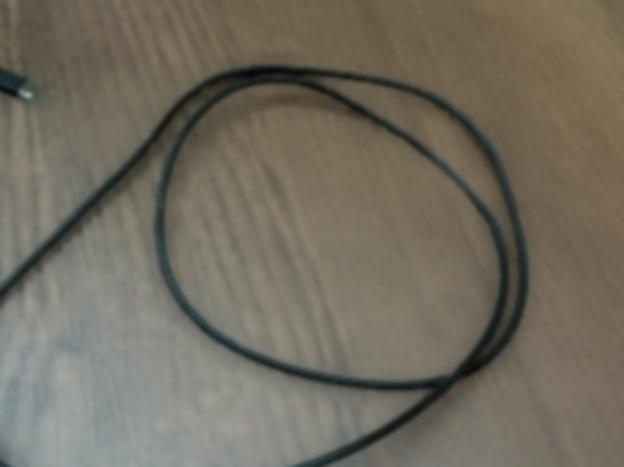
1. For my depth test, please say which of the spot at (608, 343) and the spot at (511, 97) is the farther object.
The spot at (511, 97).
2. Determine whether the spot at (246, 210) is positioned at a distance of less than 80cm from the camera. Reply YES or NO.
YES
3. the depth at the spot at (172, 282)? Round it.
Estimated at 40cm.
4. How far does the spot at (280, 133) lie from the point of view of this shot? Round it.
Estimated at 47cm.
5. In three-dimensional space, how far apart are the spot at (280, 133) and the spot at (172, 282)? Round it.
Roughly 12cm in a straight line.
6. Estimate the camera's range to the spot at (218, 203). Round it.
Roughly 44cm from the viewpoint.
7. How far into the scene is the spot at (526, 22), counting from the camera? Round it.
57cm.
